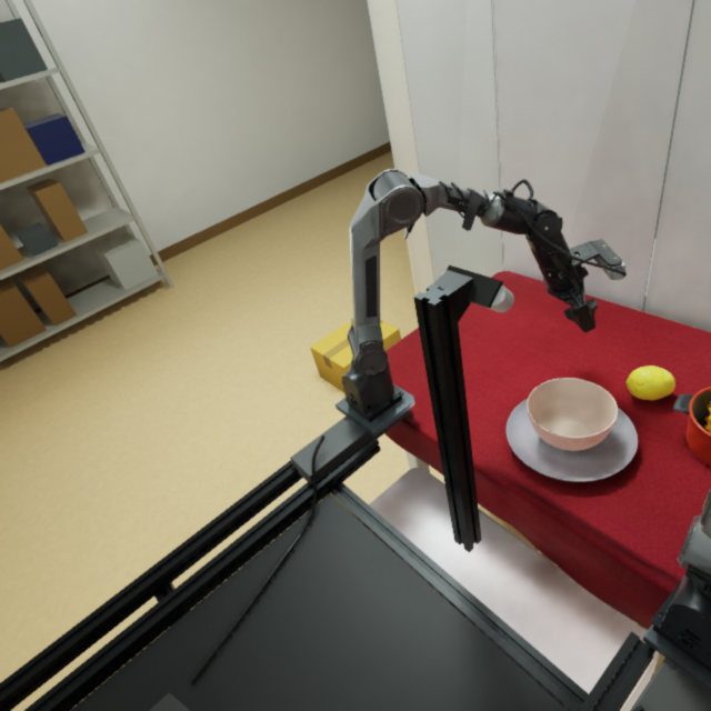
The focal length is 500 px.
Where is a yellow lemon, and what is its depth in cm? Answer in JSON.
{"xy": [648, 378], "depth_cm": 91.8}
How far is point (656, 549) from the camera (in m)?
0.737
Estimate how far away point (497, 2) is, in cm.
107.9
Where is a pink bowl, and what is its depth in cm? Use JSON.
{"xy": [563, 423], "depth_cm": 93.3}
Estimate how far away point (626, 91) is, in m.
0.968
